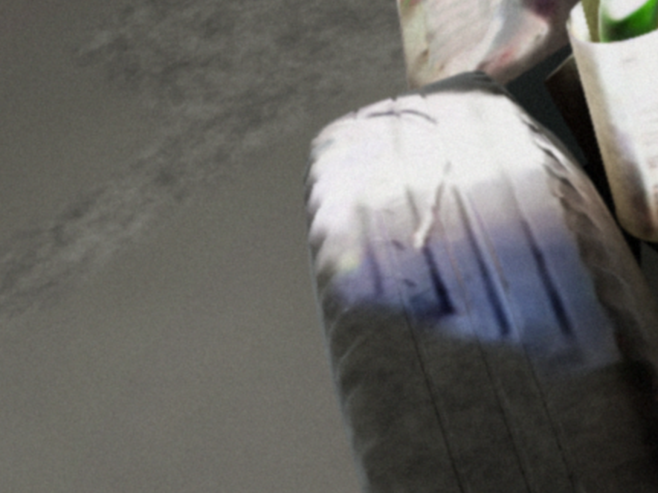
**Which of these two is further from the camera: the spot at pixel (481, 78), the spot at pixel (359, 464)?**
The spot at pixel (481, 78)

**what is distance of the spot at pixel (458, 106) to the camera**
634 mm

**distance camera the spot at pixel (614, 325)**
478 mm

**Depth reading at the spot at pixel (620, 270)?**
528 mm

**What's the camera depth reading for the spot at pixel (568, 341)?**
479 mm

**Give the depth of the spot at pixel (554, 255) relative to the camera.**
505 mm

**Say how far the spot at pixel (620, 270) is from the spot at pixel (458, 106).**
177 mm

**What's the length of the vector from the spot at pixel (359, 464) to the spot at pixel (554, 255)?**
170 mm

